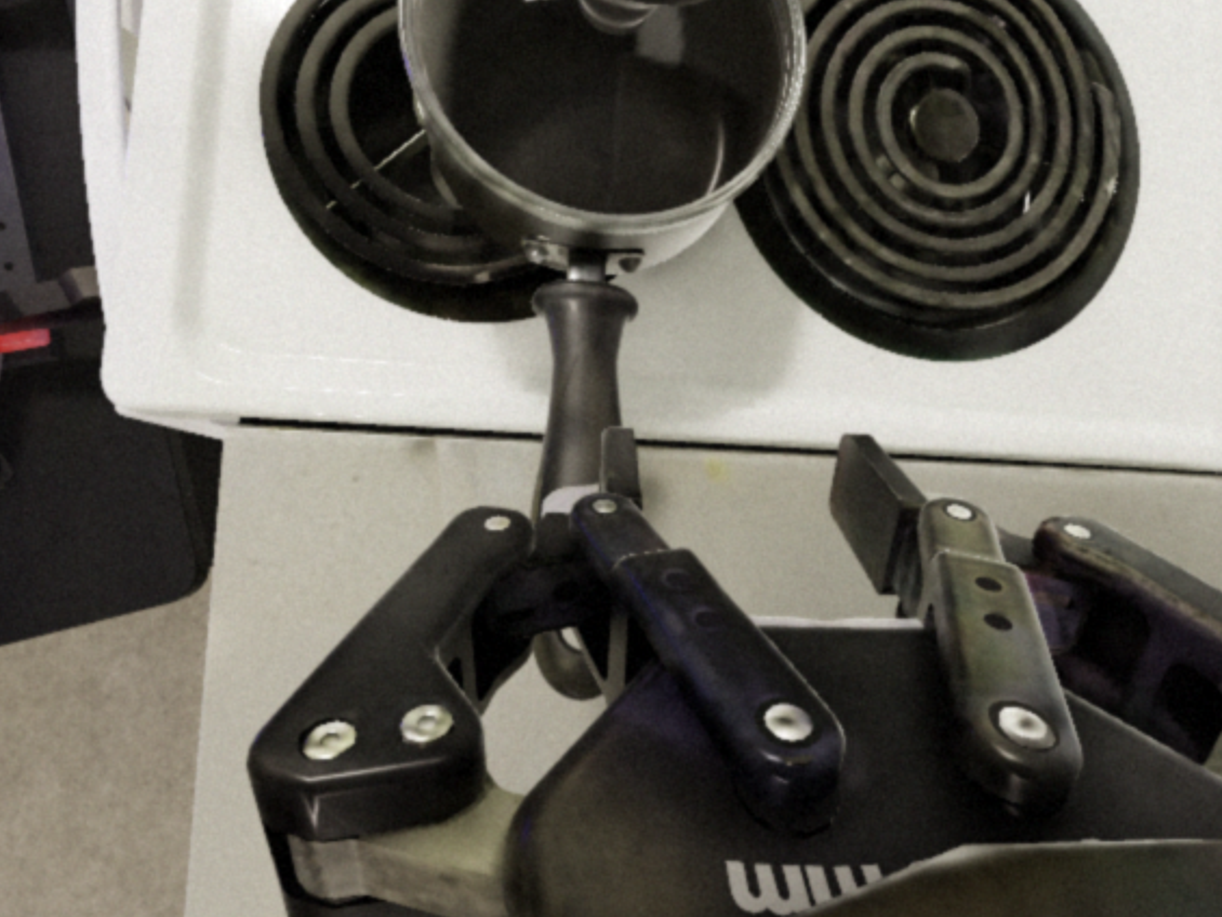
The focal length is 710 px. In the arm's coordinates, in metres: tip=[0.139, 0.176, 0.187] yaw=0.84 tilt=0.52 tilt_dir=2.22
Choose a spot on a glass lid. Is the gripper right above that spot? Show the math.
Glass lid: pixel (643, 27)
Going straight down, the gripper lands at: (629, 481)
Error right in the picture ≈ -0.014 m
Error up in the picture ≈ 0.152 m
Picture right, in the arm's axes = (cos(yaw), sin(yaw)) = (cos(0.84), sin(0.84)) = (0.667, 0.745)
Picture up, in the arm's axes = (-sin(yaw), cos(yaw)) = (-0.745, 0.667)
Move = error right × picture right + error up × picture up = -0.014 × (0.667, 0.745) + 0.152 × (-0.745, 0.667) = (-0.123, 0.091) m
Goal = tip + move = (0.139, 0.176) + (-0.123, 0.091) = (0.016, 0.267) m
Length of the move = √((-0.123)² + 0.091²) = 0.153 m
Lined up (within 0.02 m)? 0.153 ≥ 0.02, so no
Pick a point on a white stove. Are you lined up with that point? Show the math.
White stove: pixel (109, 137)
Going straight down, the gripper lands at: (629, 481)
Error right in the picture ≈ -0.259 m
Error up in the picture ≈ 0.166 m
Picture right, in the arm's axes = (cos(yaw), sin(yaw)) = (cos(0.84), sin(0.84)) = (0.667, 0.745)
Picture up, in the arm's axes = (-sin(yaw), cos(yaw)) = (-0.745, 0.667)
Move = error right × picture right + error up × picture up = -0.259 × (0.667, 0.745) + 0.166 × (-0.745, 0.667) = (-0.296, -0.082) m
Goal = tip + move = (0.139, 0.176) + (-0.296, -0.082) = (-0.157, 0.094) m
Length of the move = √((-0.296)² + (-0.082)²) = 0.307 m
Lined up (within 0.02 m)? 0.307 ≥ 0.02, so no
